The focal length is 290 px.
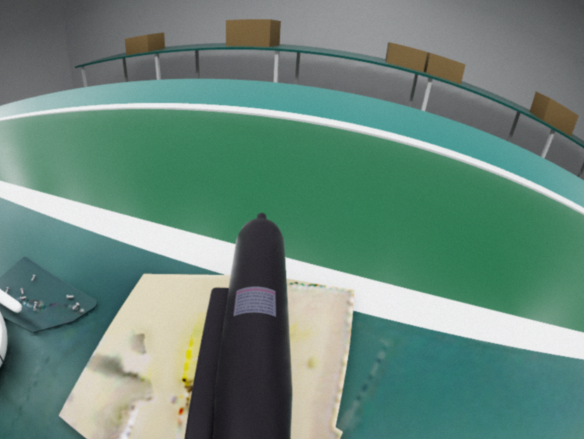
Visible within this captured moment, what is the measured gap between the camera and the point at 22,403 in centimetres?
11.2

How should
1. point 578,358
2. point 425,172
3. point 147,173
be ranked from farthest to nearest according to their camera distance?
point 425,172 → point 147,173 → point 578,358

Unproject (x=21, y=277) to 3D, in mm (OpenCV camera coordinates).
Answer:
(-281, 52, 201)

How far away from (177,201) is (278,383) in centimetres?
27.5

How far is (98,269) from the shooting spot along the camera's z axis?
23.0 cm

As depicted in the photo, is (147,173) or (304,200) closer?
(304,200)

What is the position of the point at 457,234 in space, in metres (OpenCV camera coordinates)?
(0.210, 0.014, 0.325)

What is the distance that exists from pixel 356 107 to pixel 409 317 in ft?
2.20

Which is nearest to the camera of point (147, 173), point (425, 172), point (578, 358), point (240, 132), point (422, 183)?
point (578, 358)

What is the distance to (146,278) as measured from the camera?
0.22 meters

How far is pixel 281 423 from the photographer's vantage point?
87 millimetres

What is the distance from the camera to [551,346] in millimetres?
193

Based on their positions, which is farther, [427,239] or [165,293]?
[427,239]

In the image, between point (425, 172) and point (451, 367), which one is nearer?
point (451, 367)

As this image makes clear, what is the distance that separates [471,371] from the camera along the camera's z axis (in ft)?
0.59

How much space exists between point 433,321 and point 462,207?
234mm

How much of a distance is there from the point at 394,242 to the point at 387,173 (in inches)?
6.71

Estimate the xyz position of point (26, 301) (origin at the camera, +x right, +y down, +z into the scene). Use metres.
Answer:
(-0.250, 0.071, 0.181)

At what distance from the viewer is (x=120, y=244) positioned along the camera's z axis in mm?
259

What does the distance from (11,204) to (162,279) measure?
1.160 ft

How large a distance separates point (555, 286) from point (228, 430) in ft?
1.37

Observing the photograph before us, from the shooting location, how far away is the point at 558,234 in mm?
366

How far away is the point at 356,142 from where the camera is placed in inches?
20.69
